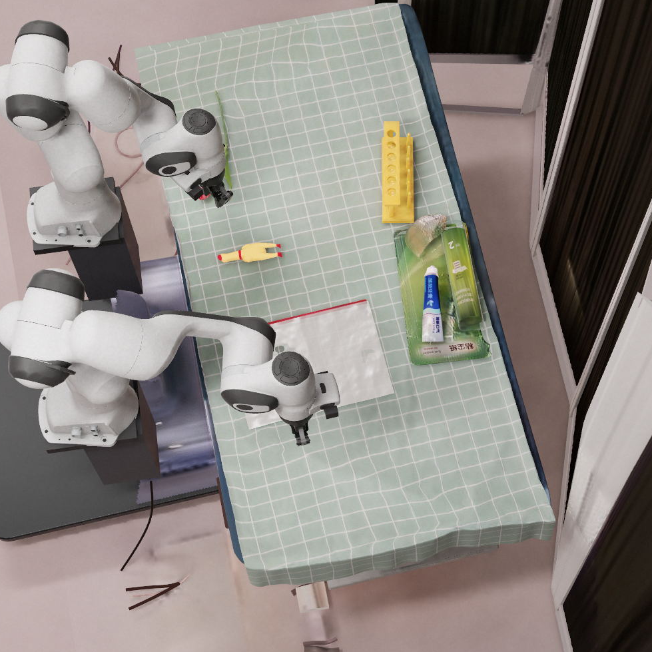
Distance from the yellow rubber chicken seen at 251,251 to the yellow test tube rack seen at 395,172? 0.39 meters
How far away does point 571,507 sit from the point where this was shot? 3.16 meters
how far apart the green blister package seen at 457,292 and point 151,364 0.95 meters
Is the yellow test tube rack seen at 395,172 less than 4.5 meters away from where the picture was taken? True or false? True
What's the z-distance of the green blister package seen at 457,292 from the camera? 3.28 meters
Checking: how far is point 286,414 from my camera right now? 2.78 meters
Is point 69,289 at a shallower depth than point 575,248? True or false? True
